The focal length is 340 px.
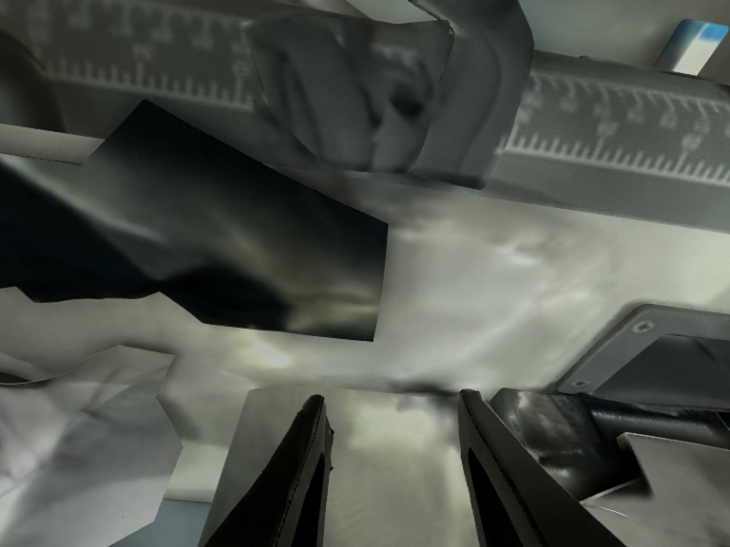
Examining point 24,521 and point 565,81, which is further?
point 24,521

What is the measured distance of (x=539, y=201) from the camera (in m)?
0.102

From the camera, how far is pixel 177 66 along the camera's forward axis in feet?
0.289

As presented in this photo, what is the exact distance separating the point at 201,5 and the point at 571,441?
214 millimetres

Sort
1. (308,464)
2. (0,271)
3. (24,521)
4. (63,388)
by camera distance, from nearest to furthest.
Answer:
(308,464) → (0,271) → (63,388) → (24,521)

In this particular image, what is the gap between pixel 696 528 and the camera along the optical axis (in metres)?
0.131

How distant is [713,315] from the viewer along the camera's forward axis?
12.6 centimetres

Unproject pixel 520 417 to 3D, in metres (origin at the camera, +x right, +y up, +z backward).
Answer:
(0.074, -0.069, -0.162)

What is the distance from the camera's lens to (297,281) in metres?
0.116

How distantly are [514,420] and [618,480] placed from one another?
4.5 cm

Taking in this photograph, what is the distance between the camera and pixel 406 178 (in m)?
0.099

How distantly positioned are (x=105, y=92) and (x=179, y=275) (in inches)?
2.29

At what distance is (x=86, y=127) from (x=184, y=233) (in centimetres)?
3.7

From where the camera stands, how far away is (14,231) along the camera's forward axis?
0.365 feet

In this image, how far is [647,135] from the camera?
96 mm

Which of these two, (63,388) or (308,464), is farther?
(63,388)

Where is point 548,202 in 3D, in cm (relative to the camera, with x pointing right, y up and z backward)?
(5.6, 2.2, -10.3)
